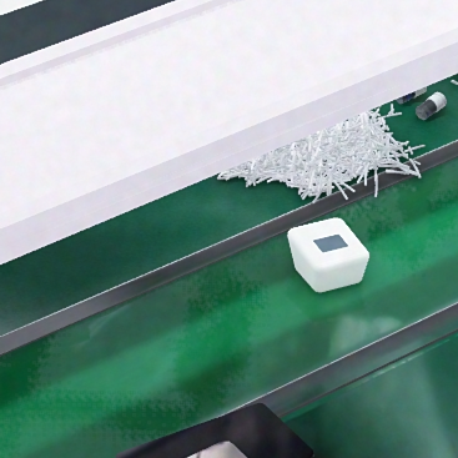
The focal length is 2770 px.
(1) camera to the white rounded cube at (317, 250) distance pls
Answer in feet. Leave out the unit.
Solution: 13.6
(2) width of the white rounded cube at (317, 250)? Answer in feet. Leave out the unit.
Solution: 0.4
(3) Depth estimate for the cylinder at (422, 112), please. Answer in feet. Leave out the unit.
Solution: 15.0
